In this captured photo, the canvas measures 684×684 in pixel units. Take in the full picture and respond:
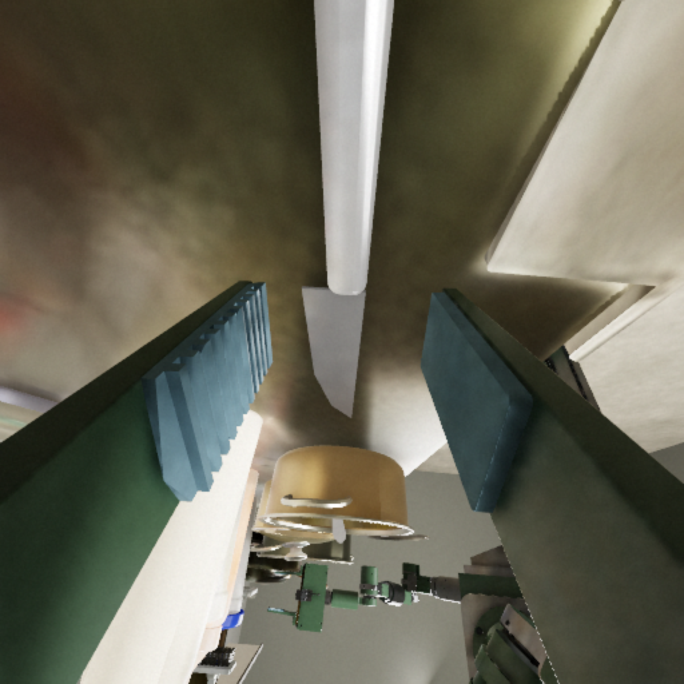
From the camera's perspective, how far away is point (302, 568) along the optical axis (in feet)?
3.113

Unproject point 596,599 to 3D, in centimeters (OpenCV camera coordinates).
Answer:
(2.3, 2.4, 2.8)

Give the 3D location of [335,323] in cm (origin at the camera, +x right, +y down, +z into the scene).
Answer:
(-0.4, -1.1, 18.6)

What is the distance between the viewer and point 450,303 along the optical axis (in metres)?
0.070

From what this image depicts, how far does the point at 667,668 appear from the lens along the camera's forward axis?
22mm

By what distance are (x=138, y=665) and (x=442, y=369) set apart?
0.279 metres

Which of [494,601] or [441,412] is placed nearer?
[441,412]

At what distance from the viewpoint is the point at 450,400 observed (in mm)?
61

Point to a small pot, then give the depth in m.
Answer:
[298, 489], 0.368 m

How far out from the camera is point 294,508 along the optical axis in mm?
357

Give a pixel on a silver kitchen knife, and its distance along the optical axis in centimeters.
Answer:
(348,47), 7.9 centimeters

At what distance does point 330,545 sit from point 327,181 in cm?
76.3

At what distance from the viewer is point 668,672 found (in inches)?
0.85

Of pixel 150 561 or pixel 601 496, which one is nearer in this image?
pixel 601 496

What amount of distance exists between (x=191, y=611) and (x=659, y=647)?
0.292m

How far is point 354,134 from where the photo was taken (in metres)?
0.095

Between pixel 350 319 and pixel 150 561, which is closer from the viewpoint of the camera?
pixel 350 319

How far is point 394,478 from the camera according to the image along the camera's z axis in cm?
39.7
